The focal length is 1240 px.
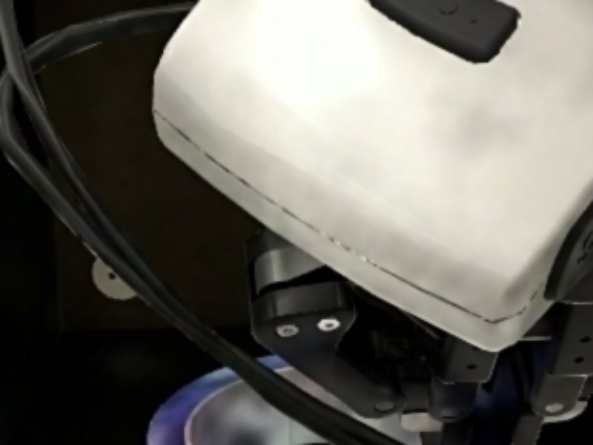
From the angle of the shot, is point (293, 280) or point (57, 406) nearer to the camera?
point (293, 280)

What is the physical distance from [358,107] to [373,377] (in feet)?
0.50

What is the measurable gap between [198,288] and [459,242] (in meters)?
0.52

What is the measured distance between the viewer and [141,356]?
63.9cm

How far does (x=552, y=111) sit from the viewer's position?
16.2 cm

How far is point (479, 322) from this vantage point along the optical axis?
0.16 meters

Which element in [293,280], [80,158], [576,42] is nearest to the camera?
[576,42]

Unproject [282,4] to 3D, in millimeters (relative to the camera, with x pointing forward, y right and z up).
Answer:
(176, -2, 31)

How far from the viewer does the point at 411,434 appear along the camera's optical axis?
0.38m

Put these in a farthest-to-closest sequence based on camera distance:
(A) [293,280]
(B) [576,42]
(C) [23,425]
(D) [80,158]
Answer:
1. (D) [80,158]
2. (C) [23,425]
3. (A) [293,280]
4. (B) [576,42]

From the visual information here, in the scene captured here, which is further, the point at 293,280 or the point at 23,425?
the point at 23,425

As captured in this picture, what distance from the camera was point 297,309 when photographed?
0.28 m

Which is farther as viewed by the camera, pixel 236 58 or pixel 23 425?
pixel 23 425

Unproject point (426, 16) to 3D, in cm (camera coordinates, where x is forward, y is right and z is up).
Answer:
(16.9, 1.8, 2.8)

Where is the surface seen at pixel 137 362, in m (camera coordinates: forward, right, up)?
(0.632, -0.082, -0.072)

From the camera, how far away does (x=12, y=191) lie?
0.57m

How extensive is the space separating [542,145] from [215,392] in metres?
0.23

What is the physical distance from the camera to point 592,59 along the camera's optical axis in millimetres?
164

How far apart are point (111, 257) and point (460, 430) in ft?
0.51

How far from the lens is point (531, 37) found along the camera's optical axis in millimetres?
167

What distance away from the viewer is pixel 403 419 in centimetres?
33.3

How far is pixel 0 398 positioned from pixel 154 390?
3.45 inches
